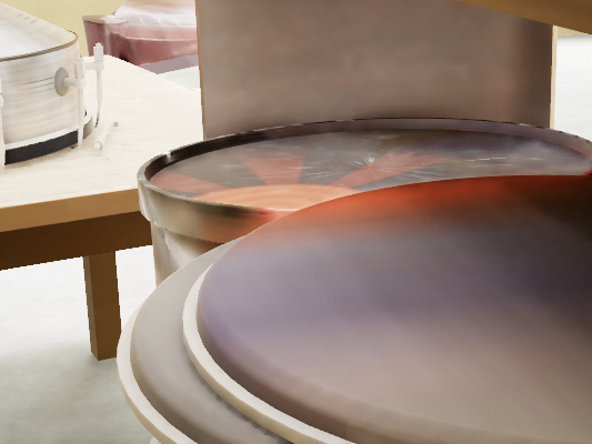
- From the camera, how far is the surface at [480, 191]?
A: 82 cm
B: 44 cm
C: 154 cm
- B
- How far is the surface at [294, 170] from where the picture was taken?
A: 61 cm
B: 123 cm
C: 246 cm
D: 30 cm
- A
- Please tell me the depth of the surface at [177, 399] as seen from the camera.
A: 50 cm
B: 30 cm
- B
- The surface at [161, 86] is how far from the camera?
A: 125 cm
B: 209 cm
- A
